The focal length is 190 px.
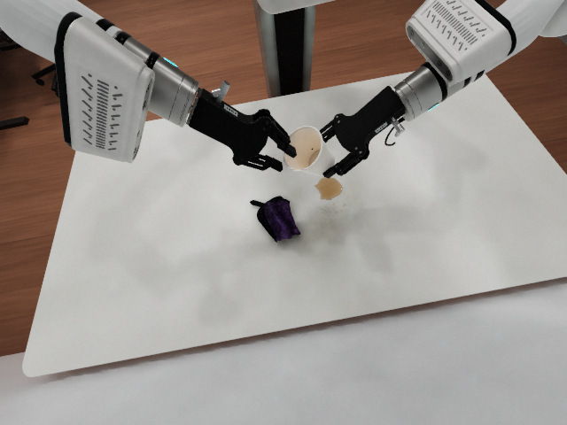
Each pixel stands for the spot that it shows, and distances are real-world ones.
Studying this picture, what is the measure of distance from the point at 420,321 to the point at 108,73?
53.1cm

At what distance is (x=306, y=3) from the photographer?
0.40 metres

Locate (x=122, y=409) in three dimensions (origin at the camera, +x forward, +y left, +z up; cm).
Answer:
(24.2, 20.8, -25.5)

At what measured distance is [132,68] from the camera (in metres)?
0.12

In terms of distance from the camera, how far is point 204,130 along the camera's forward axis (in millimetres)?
243

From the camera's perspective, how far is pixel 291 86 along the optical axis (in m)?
0.74

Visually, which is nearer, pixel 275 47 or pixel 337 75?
pixel 275 47

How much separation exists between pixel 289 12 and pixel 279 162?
53.0cm

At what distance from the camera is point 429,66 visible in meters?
0.24

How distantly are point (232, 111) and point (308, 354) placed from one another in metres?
0.38

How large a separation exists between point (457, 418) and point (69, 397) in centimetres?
54.2

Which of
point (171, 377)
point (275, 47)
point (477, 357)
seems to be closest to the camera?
point (477, 357)

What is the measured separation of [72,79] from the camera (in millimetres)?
114

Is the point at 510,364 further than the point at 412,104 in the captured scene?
No

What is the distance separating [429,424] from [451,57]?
1.008ft

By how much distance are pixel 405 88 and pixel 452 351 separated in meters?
0.34

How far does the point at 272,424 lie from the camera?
0.17m

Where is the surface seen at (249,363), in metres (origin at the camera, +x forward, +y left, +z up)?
(0.314, 0.057, -0.253)

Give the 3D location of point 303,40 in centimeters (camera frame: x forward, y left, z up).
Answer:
(60.5, -6.4, 55.5)

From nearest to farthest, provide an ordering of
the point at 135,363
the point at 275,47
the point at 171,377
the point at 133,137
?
the point at 133,137
the point at 171,377
the point at 135,363
the point at 275,47

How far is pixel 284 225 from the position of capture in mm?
465

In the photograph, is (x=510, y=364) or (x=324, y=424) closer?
(x=324, y=424)

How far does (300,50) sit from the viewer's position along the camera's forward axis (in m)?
0.63
